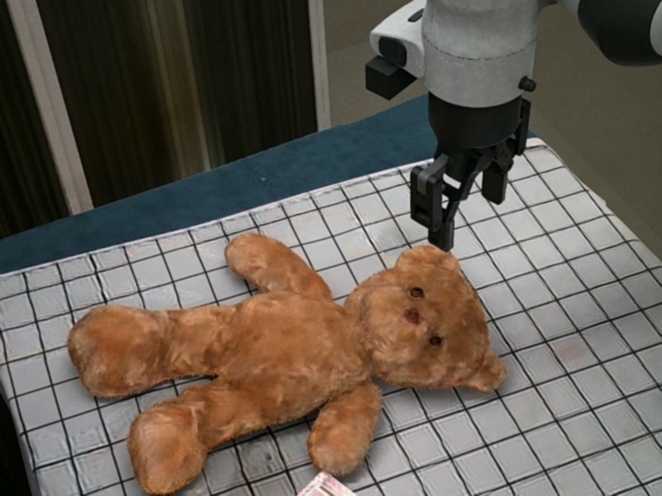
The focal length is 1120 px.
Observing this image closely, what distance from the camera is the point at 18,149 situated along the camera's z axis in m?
1.507

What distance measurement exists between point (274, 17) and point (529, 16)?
3.402 feet

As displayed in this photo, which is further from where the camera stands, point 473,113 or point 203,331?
point 203,331

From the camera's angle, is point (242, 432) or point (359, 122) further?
point (359, 122)

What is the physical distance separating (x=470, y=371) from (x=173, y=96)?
0.845 m

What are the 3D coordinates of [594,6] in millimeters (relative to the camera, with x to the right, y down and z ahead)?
(180, -165, 763)

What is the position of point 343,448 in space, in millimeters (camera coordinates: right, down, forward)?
(12, 187, 1044)

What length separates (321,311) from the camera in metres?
1.111

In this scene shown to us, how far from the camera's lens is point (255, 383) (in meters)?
1.085

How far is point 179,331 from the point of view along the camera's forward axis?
1.139 m

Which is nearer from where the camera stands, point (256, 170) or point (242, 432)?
point (242, 432)

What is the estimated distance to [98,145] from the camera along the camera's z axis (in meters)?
1.695

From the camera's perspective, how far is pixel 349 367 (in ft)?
3.555

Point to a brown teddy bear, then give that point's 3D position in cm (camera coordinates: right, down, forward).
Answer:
(285, 357), at (-4.4, 10.6, 107.6)

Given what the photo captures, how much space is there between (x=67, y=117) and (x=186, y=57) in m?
0.219

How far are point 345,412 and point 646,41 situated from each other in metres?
0.476

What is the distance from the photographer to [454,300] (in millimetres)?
1100

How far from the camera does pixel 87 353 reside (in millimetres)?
1107
